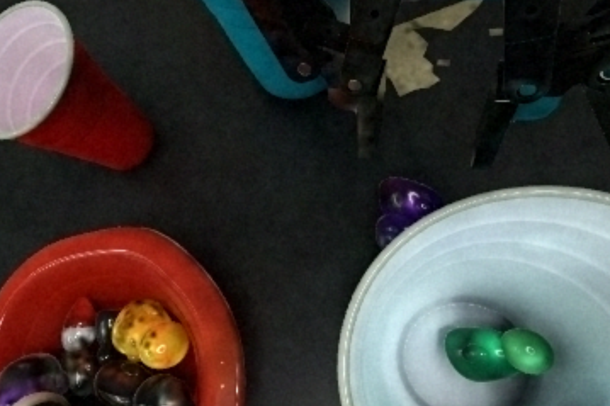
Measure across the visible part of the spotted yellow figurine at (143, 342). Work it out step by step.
Physical size ≈ 3.5 cm
Endpoints: (128, 358), (169, 317)
Size in the image = √((169 − 128)² + (358 − 317)²) = 58 px
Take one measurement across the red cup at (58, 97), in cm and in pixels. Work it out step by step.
Physical size ≈ 6.7 cm
Endpoints: (7, 139), (98, 66)
Size in the image = √((98 − 7)² + (139 − 66)²) = 117 px
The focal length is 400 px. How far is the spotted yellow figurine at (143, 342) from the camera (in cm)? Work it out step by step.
Depth = focal length × physical size ÷ size in the image = 400 × 3.5 ÷ 58 = 24.1 cm
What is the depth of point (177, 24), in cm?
31.4
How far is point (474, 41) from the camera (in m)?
0.236
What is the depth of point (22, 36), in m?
0.236
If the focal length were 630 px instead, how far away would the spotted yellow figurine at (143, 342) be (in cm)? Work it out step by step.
Depth = focal length × physical size ÷ size in the image = 630 × 3.5 ÷ 58 = 38.0 cm
